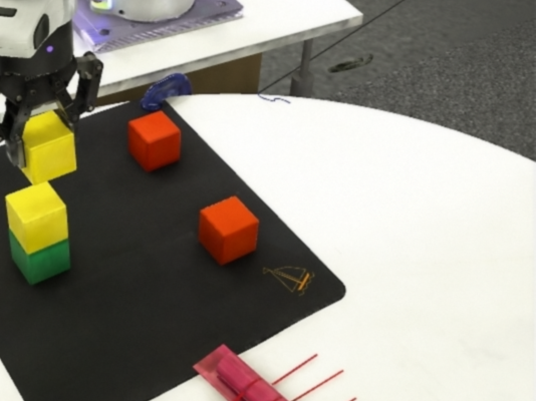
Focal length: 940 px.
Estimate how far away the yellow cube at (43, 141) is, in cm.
96.9
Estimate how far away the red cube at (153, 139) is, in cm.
120.6
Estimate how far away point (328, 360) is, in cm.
98.3
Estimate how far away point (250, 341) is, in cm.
99.5
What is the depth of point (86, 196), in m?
1.156
